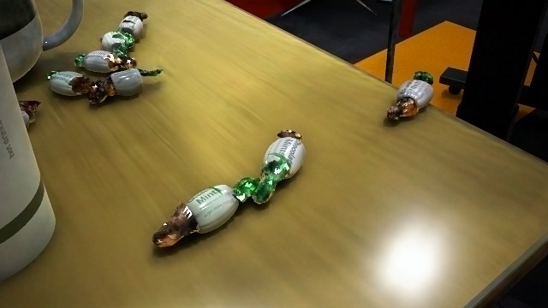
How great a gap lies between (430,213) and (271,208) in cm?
8.1

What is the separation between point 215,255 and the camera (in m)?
0.223

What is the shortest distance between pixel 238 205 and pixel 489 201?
0.130 meters

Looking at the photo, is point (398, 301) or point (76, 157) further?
point (76, 157)

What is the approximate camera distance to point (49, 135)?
30.8 cm

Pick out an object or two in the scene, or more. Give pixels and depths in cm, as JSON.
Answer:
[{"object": "wrapped mint", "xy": [110, 43], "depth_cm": 37.9}]

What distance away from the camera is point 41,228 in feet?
0.743

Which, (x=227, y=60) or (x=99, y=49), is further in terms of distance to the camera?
(x=99, y=49)

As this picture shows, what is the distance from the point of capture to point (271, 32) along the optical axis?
41.3 centimetres

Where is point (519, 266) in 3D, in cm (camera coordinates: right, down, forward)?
(11.0, 5.1, 20.9)

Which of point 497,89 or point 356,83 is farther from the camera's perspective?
point 497,89

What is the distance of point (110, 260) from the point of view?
0.224 m

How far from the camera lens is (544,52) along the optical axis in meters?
1.323

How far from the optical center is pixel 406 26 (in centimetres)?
60.3

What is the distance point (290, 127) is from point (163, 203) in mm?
96

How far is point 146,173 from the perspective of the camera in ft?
0.895

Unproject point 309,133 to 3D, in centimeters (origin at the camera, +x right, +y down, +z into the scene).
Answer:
(2.2, -1.3, 29.4)

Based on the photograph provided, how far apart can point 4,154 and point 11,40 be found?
0.172 metres
